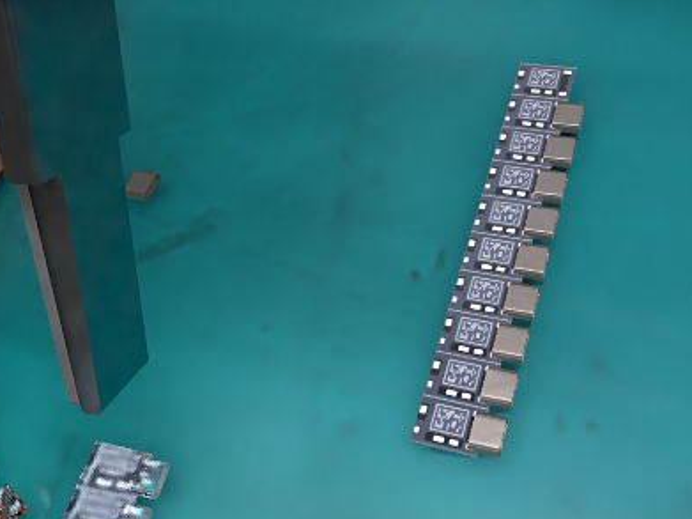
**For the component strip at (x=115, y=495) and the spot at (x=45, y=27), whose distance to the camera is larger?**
component strip at (x=115, y=495)

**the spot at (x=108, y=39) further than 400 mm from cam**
No

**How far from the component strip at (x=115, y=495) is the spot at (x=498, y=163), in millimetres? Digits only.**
122

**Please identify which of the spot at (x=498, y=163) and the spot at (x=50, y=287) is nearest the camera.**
spot at (x=50, y=287)

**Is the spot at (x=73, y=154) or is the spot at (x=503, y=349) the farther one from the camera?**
spot at (x=503, y=349)

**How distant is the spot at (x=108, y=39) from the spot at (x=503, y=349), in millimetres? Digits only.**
106

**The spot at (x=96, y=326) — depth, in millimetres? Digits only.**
165

